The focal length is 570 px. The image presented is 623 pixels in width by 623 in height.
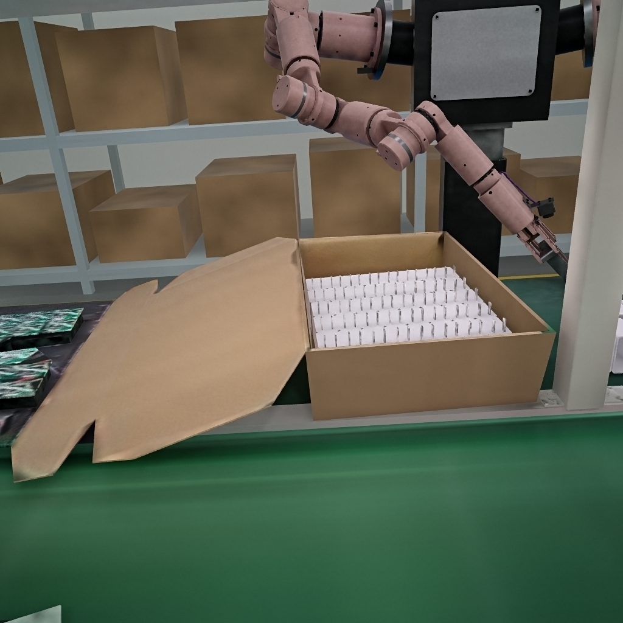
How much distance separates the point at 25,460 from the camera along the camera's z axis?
565 millimetres

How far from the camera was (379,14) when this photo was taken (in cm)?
121.4

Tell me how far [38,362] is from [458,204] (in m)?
0.984

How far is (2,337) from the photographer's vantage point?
818 millimetres

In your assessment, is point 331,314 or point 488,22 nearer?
point 331,314

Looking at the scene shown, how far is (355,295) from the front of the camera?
78.5 centimetres

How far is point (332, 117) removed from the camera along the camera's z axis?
105.0 cm

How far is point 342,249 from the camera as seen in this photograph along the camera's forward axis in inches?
37.25

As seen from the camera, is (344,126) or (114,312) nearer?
(114,312)

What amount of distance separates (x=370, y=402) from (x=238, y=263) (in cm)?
41.6

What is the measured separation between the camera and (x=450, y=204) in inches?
53.02

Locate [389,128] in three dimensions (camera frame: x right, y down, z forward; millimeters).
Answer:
(126, -295, 911)

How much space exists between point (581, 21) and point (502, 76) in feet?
0.615

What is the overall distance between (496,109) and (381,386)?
88.6 cm

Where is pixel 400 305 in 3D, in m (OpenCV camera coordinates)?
(0.119, -0.009, 0.753)

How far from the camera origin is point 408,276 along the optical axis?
83.1 centimetres
